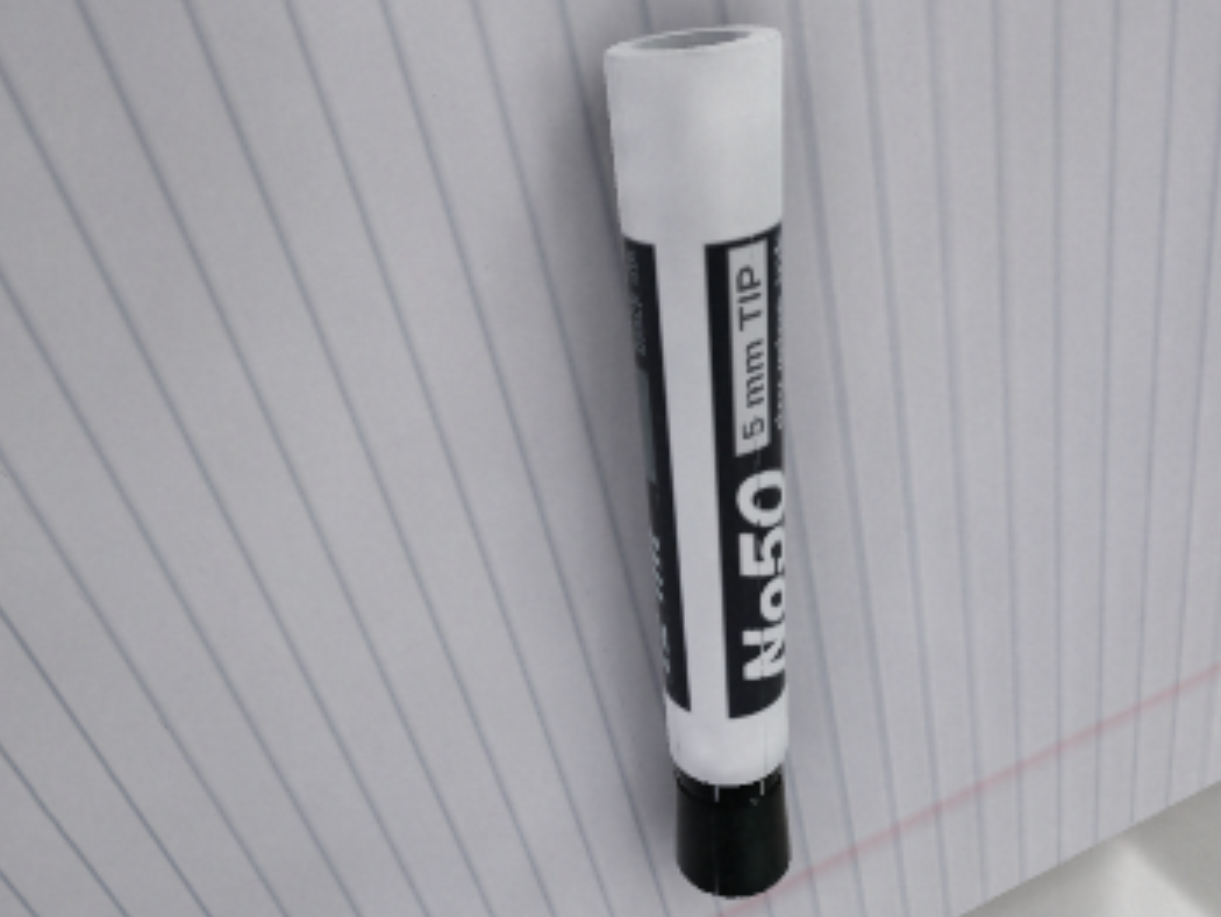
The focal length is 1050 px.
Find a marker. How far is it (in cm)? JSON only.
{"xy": [688, 308], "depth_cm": 11.0}
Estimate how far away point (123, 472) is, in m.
0.113
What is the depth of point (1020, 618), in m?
0.174
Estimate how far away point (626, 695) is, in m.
0.152
